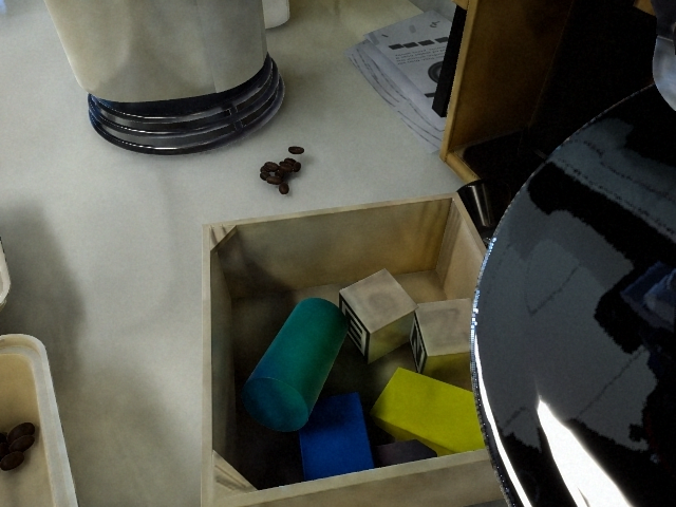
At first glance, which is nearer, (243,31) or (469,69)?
(469,69)

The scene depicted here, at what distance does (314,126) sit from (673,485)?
359 millimetres

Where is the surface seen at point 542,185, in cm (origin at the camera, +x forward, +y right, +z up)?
(10.3, 4.4, 1.5)

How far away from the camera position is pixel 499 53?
1.007 ft

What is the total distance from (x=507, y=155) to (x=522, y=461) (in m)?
0.296

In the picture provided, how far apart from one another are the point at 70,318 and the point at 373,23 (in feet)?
1.393

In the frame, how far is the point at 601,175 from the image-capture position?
9.8 centimetres

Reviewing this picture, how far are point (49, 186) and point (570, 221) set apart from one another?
1.185 feet

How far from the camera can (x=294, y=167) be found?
351 mm

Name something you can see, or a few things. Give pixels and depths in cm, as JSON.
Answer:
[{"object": "metal paper towel holder", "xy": [173, 110], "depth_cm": 35.9}, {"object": "green round block", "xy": [278, 395], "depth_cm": 18.9}, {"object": "letter cube", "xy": [364, 302], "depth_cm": 23.5}]

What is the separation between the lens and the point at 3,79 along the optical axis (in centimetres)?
44.6

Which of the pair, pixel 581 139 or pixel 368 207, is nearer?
pixel 581 139

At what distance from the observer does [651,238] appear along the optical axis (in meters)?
0.087

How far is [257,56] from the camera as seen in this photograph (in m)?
0.360

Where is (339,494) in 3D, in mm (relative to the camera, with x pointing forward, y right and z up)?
(160, 1, -81)

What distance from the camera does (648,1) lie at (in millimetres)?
187

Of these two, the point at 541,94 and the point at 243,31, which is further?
the point at 243,31

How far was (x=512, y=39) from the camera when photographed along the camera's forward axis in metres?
0.304
